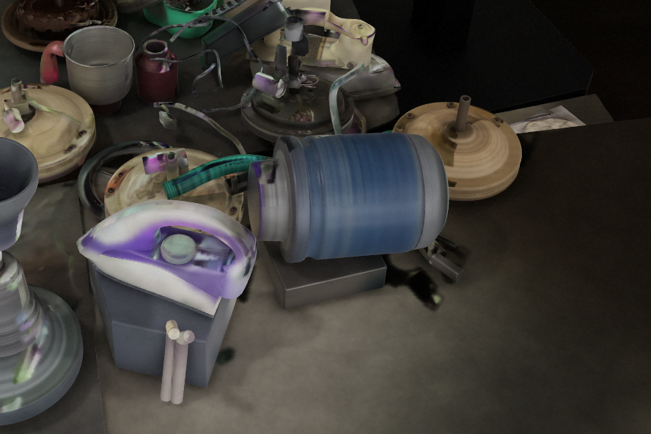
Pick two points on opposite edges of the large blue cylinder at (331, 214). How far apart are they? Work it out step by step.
Actual span: about 24.5 cm
Endpoints: (251, 228), (448, 196)
Span in pixels = sqrt((448 - 251)^2 + (228 - 196)^2) = 200 px
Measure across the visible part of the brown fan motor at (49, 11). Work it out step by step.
Actual span: about 13.4 cm
Endpoints: (17, 16), (98, 5)
Span in pixels = sqrt((98 - 17)^2 + (16 - 5)^2) = 82 px
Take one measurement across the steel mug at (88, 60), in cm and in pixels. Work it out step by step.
Actual span: about 13.4 cm
Endpoints: (56, 41), (131, 85)
Span in pixels = sqrt((131 - 56)^2 + (85 - 41)^2) = 87 px
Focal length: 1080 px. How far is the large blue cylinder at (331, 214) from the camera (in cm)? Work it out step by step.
Depth = focal length * actual span / span in pixels = 1080 * 24.5 / 200 = 132.3 cm
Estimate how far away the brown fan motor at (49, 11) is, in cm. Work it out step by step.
Depth = focal length * actual span / span in pixels = 1080 * 13.4 / 82 = 176.5 cm
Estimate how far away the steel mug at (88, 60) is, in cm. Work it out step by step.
Depth = focal length * actual span / span in pixels = 1080 * 13.4 / 87 = 166.3 cm
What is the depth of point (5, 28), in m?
1.783
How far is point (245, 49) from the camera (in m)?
1.811
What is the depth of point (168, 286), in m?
1.273
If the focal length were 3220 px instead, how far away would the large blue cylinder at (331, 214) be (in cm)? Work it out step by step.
Depth = focal length * actual span / span in pixels = 3220 * 24.5 / 200 = 394.4 cm
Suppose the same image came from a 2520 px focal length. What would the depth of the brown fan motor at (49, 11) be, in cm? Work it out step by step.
Depth = focal length * actual span / span in pixels = 2520 * 13.4 / 82 = 411.8 cm
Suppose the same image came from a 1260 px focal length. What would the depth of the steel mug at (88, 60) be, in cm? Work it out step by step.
Depth = focal length * actual span / span in pixels = 1260 * 13.4 / 87 = 194.1 cm
